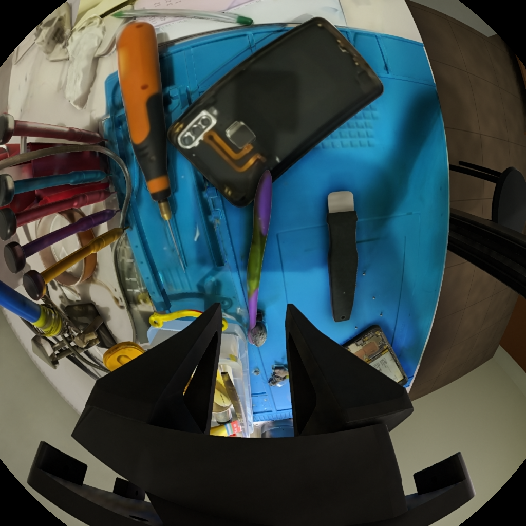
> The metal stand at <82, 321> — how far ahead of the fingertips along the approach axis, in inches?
2.3 inches
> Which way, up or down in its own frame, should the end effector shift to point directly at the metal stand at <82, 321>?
down
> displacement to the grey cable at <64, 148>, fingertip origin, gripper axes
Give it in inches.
left by 4.2 inches, up by 3.8 inches, forward by 0.6 inches
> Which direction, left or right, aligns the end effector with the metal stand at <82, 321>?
left
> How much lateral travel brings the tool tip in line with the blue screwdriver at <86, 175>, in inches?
left by 4.5 inches
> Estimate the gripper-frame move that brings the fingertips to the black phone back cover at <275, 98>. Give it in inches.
right by 0.6 inches, up by 4.6 inches, forward by 3.4 inches
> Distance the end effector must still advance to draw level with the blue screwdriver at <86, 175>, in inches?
1.6 inches
